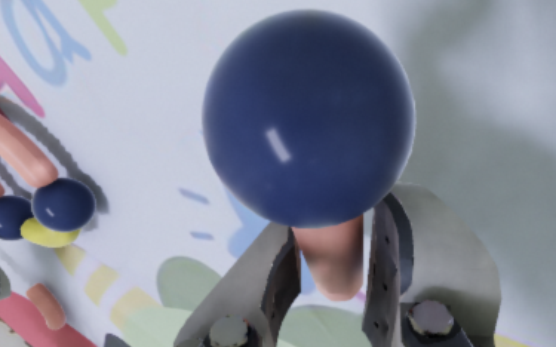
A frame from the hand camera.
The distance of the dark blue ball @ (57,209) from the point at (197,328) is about 21.1 cm.
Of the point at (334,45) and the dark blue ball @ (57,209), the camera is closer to the point at (334,45).
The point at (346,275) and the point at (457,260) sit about 5.1 cm from each other.
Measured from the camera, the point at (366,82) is 5.6 cm away.
